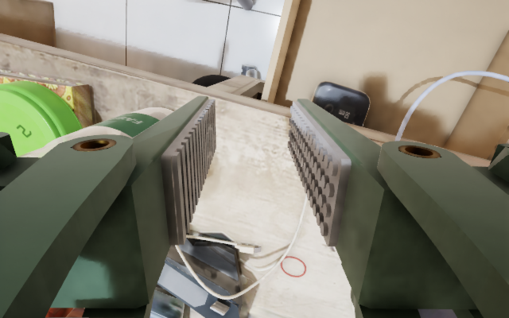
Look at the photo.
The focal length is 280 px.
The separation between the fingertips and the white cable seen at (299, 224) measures 214 mm.
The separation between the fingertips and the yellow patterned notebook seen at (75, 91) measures 249 mm.
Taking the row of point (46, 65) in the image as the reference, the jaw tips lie below it.
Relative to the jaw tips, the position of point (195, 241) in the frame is lower.
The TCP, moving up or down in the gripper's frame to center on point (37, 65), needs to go 14 mm up.
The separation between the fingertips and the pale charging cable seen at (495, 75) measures 267 mm.
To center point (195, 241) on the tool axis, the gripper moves 72 mm left and 197 mm down.
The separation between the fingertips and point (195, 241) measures 271 mm.
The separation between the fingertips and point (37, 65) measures 312 mm.
